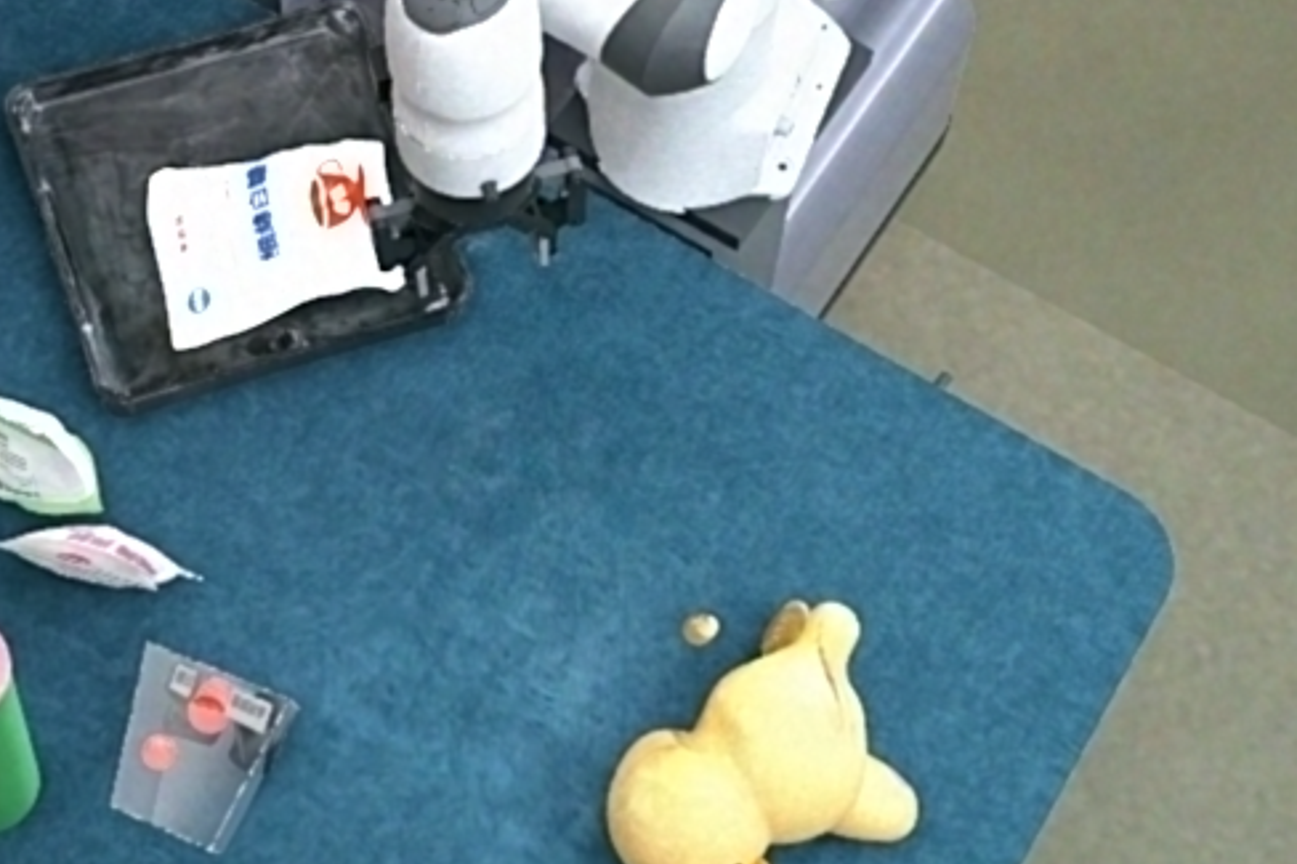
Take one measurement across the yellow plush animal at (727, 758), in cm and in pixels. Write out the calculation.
Physical size ≈ 17.5 cm
Edges: (609, 798), (860, 714)
Size in the image = sqrt((860 - 609)^2 + (798 - 714)^2) = 265 px
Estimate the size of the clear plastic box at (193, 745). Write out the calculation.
Physical size ≈ 11.3 cm
Edges: (160, 828), (223, 673)
Size in the image = sqrt((223 - 160)^2 + (828 - 673)^2) = 167 px
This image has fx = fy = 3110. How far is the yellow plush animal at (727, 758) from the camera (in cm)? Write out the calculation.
Distance from the camera = focal length * physical size / size in the image = 3110 * 17.5 / 265 = 205.4 cm
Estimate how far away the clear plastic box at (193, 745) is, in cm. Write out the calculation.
Distance from the camera = focal length * physical size / size in the image = 3110 * 11.3 / 167 = 210.4 cm
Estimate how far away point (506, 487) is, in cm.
221.2
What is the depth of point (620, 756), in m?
2.11
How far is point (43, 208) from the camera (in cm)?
228.5
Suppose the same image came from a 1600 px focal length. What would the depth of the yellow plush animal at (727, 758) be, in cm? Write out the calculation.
Distance from the camera = focal length * physical size / size in the image = 1600 * 17.5 / 265 = 105.7 cm
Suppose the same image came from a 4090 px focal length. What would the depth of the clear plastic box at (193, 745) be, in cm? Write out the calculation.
Distance from the camera = focal length * physical size / size in the image = 4090 * 11.3 / 167 = 276.7 cm
